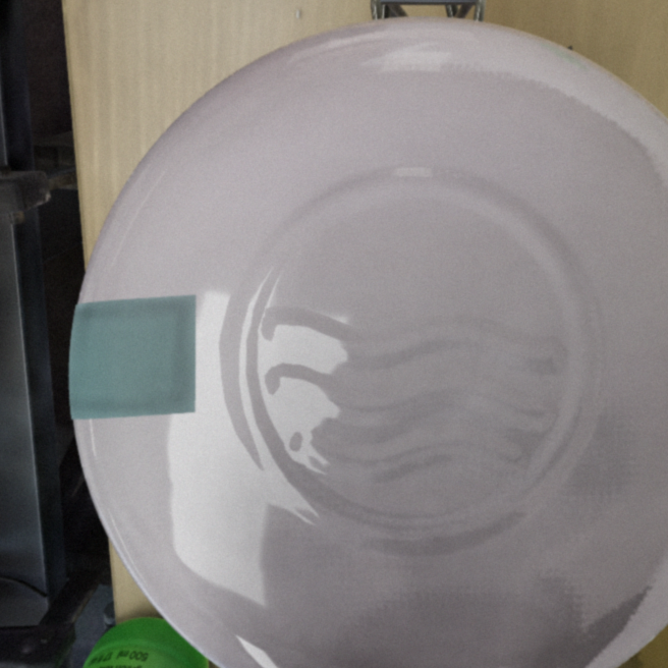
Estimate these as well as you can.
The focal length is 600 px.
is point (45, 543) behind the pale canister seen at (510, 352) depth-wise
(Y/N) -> Y
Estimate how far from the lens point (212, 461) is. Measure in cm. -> Approximately 8.3cm
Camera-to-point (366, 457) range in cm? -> Approximately 7.8cm
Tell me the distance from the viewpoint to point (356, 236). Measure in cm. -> Approximately 7.9cm
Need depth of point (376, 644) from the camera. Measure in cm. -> Approximately 7.8cm
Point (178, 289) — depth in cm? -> Approximately 8.4cm
